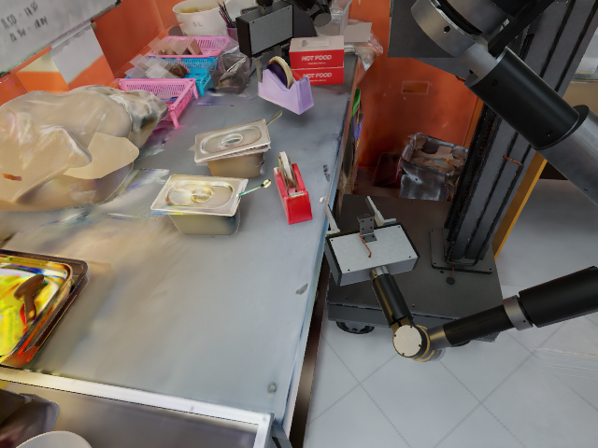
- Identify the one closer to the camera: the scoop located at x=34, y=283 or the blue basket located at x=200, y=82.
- The scoop.
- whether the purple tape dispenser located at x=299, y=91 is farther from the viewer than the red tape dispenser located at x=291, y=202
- Yes.
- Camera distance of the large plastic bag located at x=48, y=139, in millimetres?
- Approximately 800 mm.
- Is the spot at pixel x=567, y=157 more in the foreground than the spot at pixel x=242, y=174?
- Yes.
